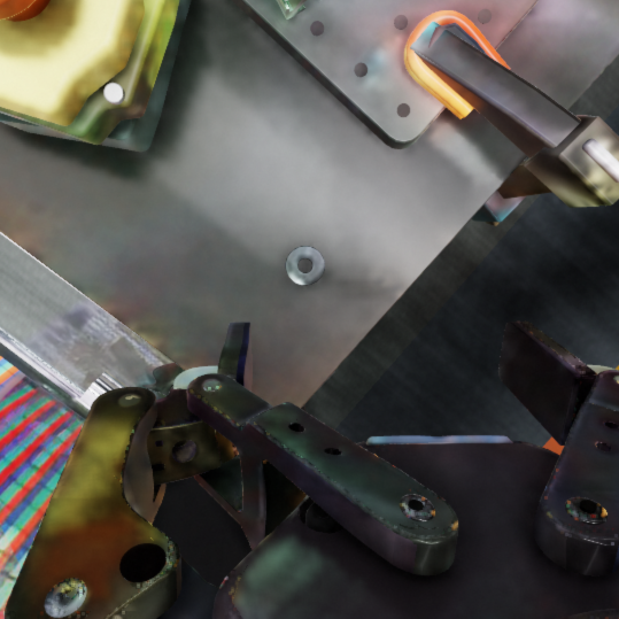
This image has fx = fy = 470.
Input: How far forward is the washer near (299, 279), measured from the fingertips along where the gripper points?
A) 3.1 cm
B) 5.7 cm
Output: B) 5.7 cm
Input: How far forward is the point at (325, 53), measured from the fingertips along where the gripper points?
A) 11.9 cm
B) 3.7 cm
C) 21.4 cm
D) 6.6 cm
Output: D) 6.6 cm
Input: How far forward is the point at (69, 215), measured from the fingertips along where the gripper points?
A) 2.8 cm
B) 6.6 cm
C) 4.3 cm
Output: B) 6.6 cm
Input: What would it take, sideways and vertically, for the arm to point at the washer near (299, 279)?
A) 2.2 cm right and 0.2 cm up
B) 2.2 cm left and 0.2 cm up
Output: B) 2.2 cm left and 0.2 cm up
Input: What horizontal-and-vertical displacement aligns the gripper with the point at (69, 215)?
A) 13.2 cm right and 3.1 cm up
B) 13.2 cm right and 3.1 cm down
C) 13.2 cm left and 3.1 cm up
D) 13.2 cm left and 3.1 cm down
Output: C) 13.2 cm left and 3.1 cm up
Input: Give the lateral move that would center the gripper on the point at (325, 53).
Output: 1.2 cm left.
Input: What's the vertical misalignment between the gripper heading and the point at (325, 53), seen in the wrist cam?
A) 10.1 cm up
B) 10.1 cm down
Output: A) 10.1 cm up
